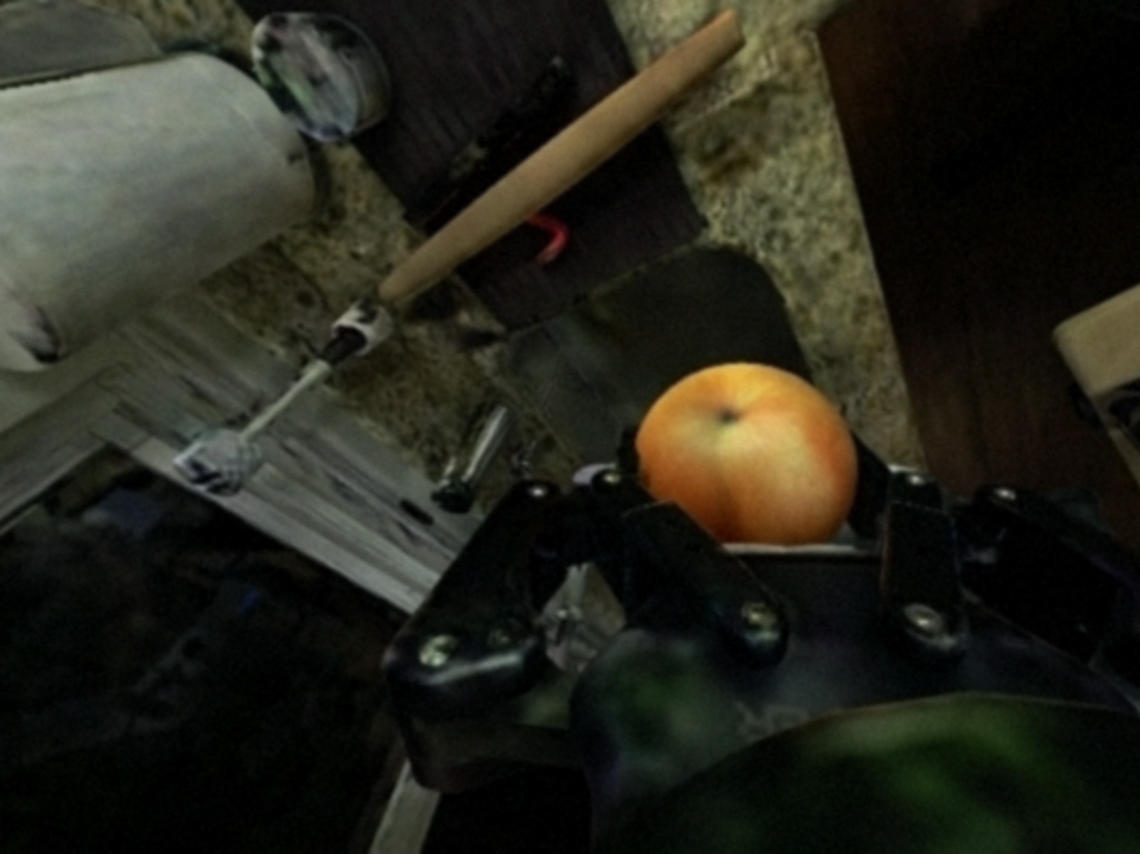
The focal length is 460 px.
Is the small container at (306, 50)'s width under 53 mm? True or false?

False.

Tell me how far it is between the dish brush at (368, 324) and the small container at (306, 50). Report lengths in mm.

295 mm.

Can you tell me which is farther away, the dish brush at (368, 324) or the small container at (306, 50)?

The dish brush.

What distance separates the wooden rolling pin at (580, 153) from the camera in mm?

404 mm.

